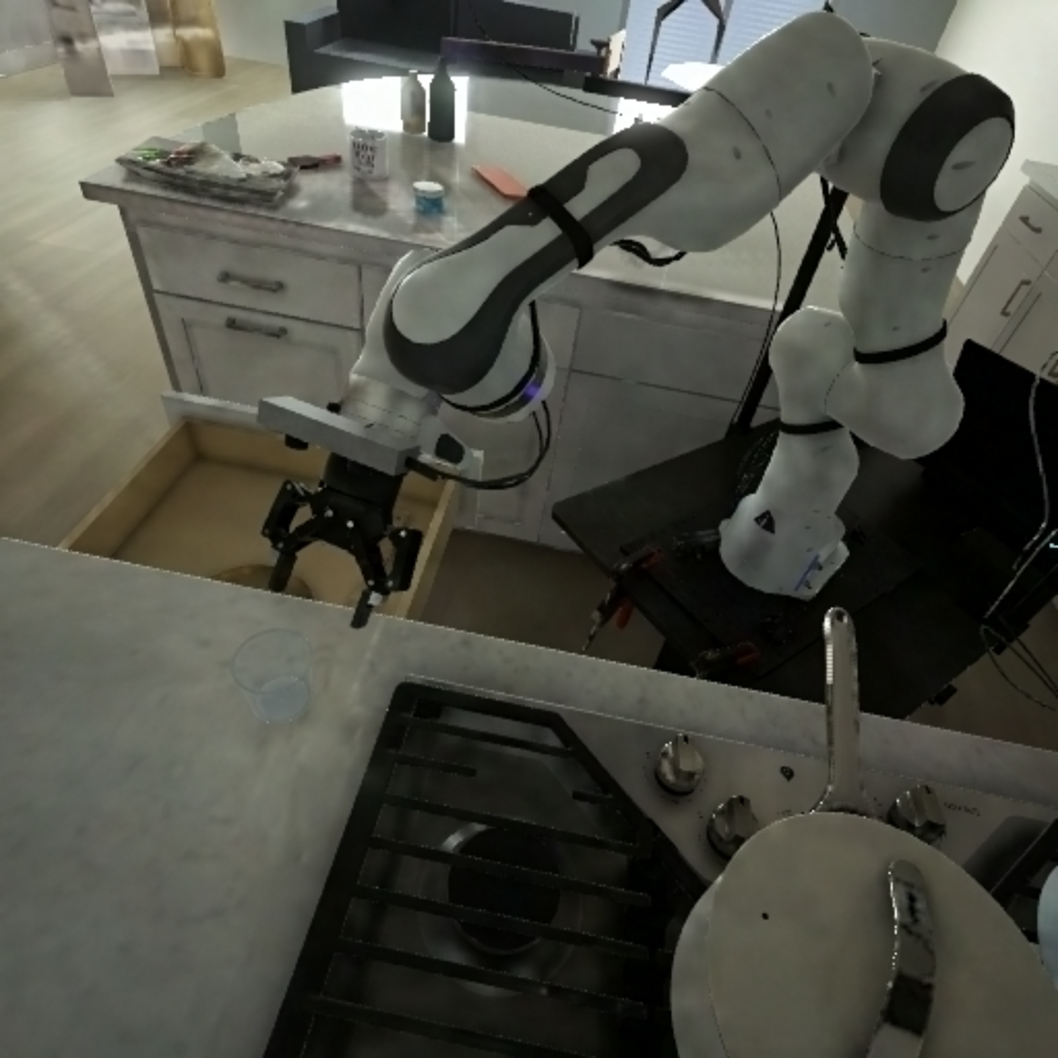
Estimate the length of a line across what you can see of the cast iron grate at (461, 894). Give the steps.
Physical size ≈ 24.5 cm
Edges: (330, 867), (644, 933)
Size in pixels = √((644 − 330)² + (933 − 867)²) = 321 px
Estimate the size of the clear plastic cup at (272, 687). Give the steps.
Physical size ≈ 8.6 cm
Edges: (272, 628), (272, 722)
Size in pixels = 722 − 628 = 94 px
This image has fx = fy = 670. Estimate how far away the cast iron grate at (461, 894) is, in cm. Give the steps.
Depth = focal length × physical size / size in pixels = 670 × 24.5 / 321 = 51.1 cm
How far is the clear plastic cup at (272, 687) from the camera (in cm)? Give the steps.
Depth = focal length × physical size / size in pixels = 670 × 8.6 / 94 = 61.3 cm
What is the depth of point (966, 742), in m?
0.695
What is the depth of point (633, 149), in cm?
47.3
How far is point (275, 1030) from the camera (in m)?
0.426
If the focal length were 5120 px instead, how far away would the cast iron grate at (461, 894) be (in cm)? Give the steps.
Depth = focal length × physical size / size in pixels = 5120 × 24.5 / 321 = 390.8 cm
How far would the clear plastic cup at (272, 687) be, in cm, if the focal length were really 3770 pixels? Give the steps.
Depth = focal length × physical size / size in pixels = 3770 × 8.6 / 94 = 344.9 cm
